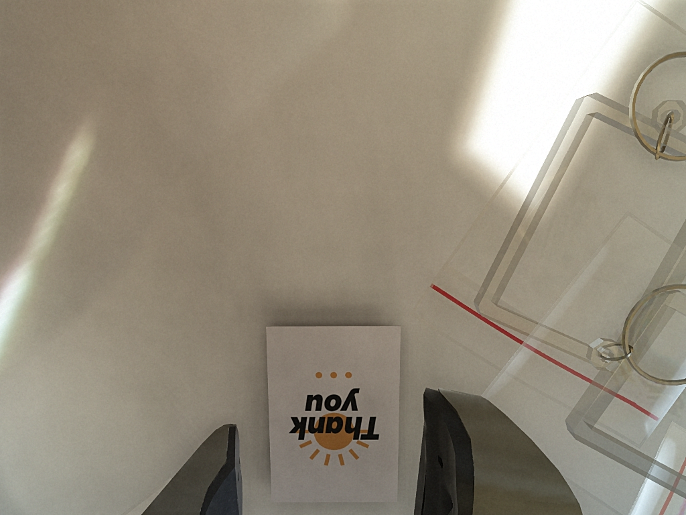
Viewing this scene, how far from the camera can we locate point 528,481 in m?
0.077

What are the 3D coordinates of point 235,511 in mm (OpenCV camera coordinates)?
(-23, 54, 106)

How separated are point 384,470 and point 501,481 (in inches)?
2.70

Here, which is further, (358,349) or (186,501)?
(358,349)

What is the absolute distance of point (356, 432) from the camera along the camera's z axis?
0.138 metres

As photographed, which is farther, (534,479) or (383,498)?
(383,498)

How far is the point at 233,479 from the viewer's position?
10.3 cm

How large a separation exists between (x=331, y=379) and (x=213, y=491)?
0.150 ft

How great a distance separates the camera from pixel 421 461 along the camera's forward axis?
0.358ft

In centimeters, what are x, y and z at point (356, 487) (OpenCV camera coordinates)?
(0.4, 6.6, 14.1)

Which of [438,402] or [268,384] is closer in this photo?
[438,402]

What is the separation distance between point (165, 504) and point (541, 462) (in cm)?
6.9

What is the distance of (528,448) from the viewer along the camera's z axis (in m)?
0.082

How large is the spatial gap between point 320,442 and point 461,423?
0.062 metres

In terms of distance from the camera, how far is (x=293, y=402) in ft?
0.446

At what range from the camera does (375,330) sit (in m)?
0.132

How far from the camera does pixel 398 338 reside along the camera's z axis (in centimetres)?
13.3

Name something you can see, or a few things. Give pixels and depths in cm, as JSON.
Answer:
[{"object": "white printed card", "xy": [310, 452], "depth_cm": 13.9}]
